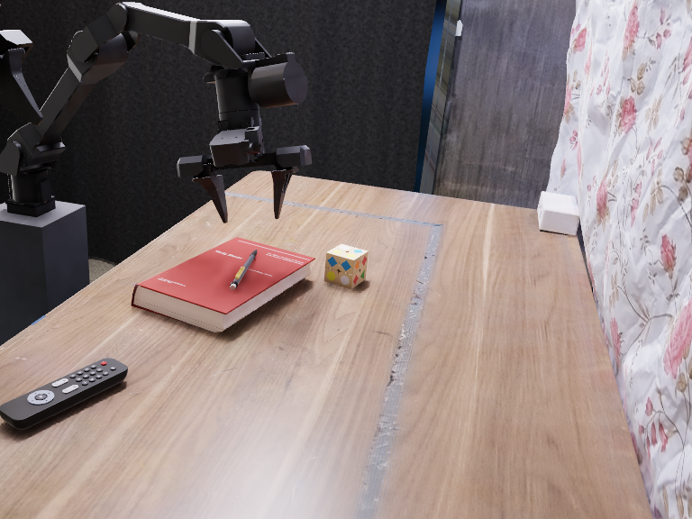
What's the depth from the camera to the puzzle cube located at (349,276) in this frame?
3.5 ft
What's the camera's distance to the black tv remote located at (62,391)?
2.4 ft
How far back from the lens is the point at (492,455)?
2.4 ft
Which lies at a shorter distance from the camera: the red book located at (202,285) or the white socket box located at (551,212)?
the red book
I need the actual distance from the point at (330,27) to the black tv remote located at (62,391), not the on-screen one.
7.1 ft
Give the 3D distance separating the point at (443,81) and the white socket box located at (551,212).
4.4 ft
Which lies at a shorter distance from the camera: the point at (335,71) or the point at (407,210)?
the point at (407,210)
